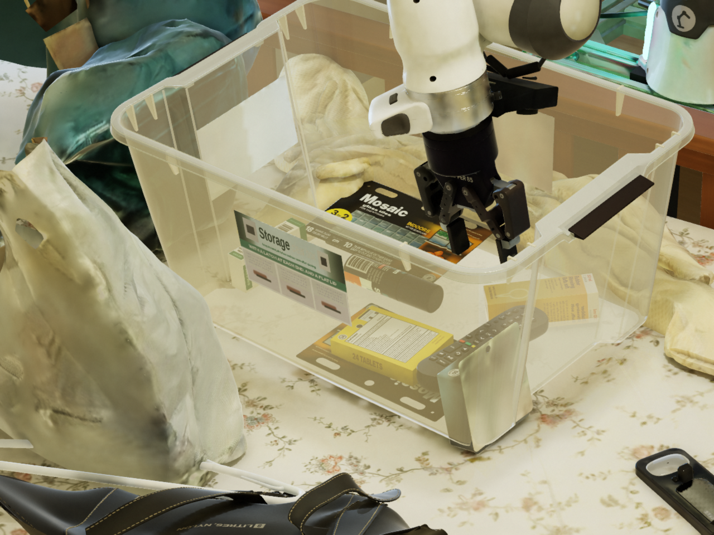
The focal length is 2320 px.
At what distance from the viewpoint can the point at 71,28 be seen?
2717mm

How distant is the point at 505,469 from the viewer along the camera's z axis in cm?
241.4

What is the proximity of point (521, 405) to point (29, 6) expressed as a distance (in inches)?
30.50

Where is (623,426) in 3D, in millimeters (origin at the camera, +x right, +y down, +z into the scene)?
(284, 170, 2464)

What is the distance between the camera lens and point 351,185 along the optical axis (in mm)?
2838

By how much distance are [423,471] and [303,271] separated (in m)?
0.246

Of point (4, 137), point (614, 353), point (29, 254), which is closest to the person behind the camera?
point (29, 254)

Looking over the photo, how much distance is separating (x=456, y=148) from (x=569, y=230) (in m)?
0.161

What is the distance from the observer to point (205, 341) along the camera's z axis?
7.840 ft

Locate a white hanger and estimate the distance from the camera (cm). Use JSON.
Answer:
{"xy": [72, 475], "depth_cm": 233.3}

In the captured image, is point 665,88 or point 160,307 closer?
point 160,307

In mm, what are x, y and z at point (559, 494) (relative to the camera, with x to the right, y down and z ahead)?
(207, 232, 2366)

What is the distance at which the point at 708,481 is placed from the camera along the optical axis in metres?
2.344

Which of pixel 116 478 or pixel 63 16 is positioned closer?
pixel 116 478

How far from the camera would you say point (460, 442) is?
244.9 centimetres

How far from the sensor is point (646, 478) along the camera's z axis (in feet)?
7.757

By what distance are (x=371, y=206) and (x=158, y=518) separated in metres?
0.706

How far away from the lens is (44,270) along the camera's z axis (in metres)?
2.273
